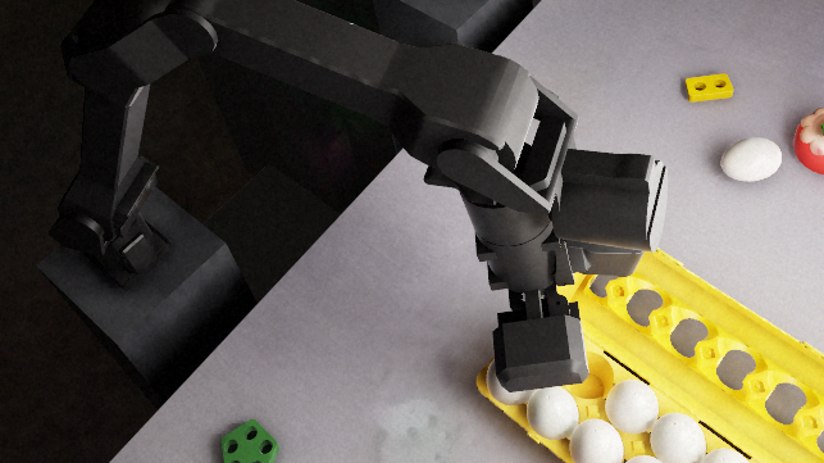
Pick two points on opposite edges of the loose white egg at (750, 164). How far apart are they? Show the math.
Real size ~ 4.0 cm
Opposite edges: (750, 137), (750, 180)
Apparent size = 180 - 137 = 43 px
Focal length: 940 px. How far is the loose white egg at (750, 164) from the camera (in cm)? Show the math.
Distance = focal length * real size / apparent size = 940 * 4.0 / 43 = 87.4 cm
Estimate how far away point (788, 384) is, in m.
0.77
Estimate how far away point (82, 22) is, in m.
0.61
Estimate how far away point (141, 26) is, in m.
0.58
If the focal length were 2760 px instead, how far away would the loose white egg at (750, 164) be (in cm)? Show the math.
Distance = focal length * real size / apparent size = 2760 * 4.0 / 43 = 256.7 cm
